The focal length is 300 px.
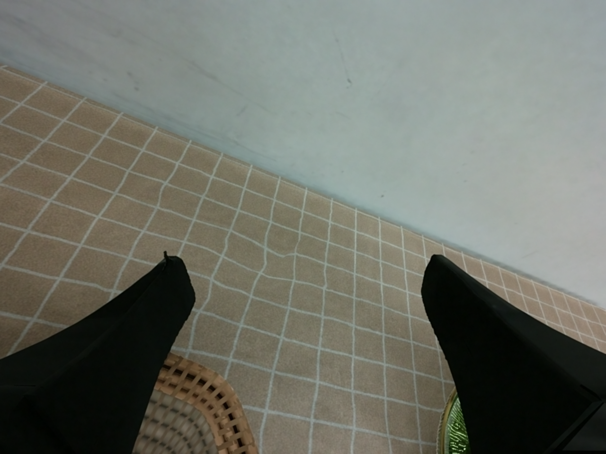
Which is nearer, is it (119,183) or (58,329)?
(58,329)

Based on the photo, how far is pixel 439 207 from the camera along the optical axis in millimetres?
532

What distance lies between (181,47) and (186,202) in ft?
0.608

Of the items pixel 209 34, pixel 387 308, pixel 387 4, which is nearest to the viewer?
pixel 387 4

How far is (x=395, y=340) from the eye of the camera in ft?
1.381

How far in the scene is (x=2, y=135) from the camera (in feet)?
1.129

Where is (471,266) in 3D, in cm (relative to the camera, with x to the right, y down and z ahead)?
(31.9, 7.5, 57.6)

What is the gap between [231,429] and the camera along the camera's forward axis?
15.9cm

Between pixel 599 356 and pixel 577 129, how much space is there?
17.81 inches

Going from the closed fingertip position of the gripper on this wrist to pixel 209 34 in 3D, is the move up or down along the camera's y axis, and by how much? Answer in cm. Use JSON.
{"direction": "up", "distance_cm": 23.9}

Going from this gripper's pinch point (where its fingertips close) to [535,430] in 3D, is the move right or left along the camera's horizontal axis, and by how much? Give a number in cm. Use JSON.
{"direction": "right", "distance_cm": 5.0}

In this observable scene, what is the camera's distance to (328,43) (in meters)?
0.340

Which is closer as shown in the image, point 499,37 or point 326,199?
point 499,37

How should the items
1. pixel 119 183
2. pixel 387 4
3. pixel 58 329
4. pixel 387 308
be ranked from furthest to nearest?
pixel 387 308, pixel 119 183, pixel 387 4, pixel 58 329

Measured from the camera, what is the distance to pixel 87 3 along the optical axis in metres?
0.337

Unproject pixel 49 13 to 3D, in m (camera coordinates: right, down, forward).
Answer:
(-0.292, -0.247, 0.350)

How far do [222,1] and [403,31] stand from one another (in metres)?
0.194

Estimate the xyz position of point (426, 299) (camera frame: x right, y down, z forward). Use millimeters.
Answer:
(50, 29, 122)

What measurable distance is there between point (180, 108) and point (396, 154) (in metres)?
0.320

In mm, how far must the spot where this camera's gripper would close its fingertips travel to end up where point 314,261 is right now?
309

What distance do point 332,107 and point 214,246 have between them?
0.237 meters

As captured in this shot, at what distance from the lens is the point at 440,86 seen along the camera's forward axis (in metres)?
0.364

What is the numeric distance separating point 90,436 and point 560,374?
0.338 ft

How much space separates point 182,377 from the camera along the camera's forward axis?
162mm

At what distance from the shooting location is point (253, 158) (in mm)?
492

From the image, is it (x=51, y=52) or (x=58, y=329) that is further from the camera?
(x=51, y=52)

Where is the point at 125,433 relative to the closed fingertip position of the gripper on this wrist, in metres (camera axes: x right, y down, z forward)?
(-0.051, 0.040, -0.041)
